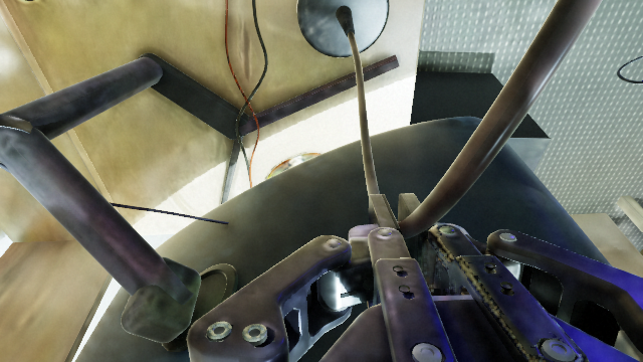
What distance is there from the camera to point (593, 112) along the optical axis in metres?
1.514

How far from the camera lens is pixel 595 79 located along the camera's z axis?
142.2 centimetres

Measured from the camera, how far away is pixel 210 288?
403mm

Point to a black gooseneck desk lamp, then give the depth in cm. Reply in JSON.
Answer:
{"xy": [486, 148], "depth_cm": 8.5}

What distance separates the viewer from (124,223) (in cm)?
35.9

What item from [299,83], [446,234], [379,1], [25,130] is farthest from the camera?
[299,83]

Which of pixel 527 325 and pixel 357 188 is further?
pixel 357 188

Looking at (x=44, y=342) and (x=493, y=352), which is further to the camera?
(x=44, y=342)

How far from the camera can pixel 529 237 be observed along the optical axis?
12.1cm

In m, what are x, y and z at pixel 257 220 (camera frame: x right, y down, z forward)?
(-0.080, 0.049, 0.461)

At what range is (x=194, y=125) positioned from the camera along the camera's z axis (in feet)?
2.102

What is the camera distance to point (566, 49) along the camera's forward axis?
0.239 ft

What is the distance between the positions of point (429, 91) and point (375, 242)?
4.004 ft

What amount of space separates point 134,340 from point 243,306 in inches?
16.10

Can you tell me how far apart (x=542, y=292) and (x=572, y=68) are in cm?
160.7

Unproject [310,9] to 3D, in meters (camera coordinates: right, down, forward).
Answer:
(-0.013, -0.217, 0.468)

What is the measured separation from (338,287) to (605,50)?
66.22 inches

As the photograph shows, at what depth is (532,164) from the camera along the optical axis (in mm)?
1103
